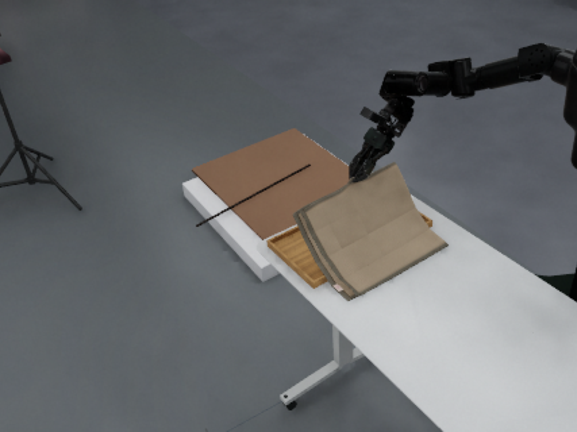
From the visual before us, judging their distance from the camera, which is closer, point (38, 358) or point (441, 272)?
point (441, 272)

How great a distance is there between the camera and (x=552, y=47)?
72.84 inches

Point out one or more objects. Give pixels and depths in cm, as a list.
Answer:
- beige towel [338, 228]: 200.3 cm
- wooden tray wall [297, 269]: 197.8 cm

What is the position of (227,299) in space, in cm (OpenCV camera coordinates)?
(-29.0, 39.6, 305.5)

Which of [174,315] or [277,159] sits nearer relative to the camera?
[174,315]

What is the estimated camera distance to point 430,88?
2.009 m

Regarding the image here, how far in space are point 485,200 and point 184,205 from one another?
1689 mm

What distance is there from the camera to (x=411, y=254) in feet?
6.614

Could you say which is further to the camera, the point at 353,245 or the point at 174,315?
the point at 174,315

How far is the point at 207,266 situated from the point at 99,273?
55.6 centimetres

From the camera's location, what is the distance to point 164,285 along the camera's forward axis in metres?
3.162

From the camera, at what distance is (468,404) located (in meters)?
1.575

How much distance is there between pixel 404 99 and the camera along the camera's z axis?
194.3 centimetres

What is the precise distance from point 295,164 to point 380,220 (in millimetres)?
1733

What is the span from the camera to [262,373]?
2689 mm

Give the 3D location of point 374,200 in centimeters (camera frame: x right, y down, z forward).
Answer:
(27.7, -5.0, 205.6)

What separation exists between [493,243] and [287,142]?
4.571 ft

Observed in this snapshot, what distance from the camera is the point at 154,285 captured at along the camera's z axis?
3167 mm
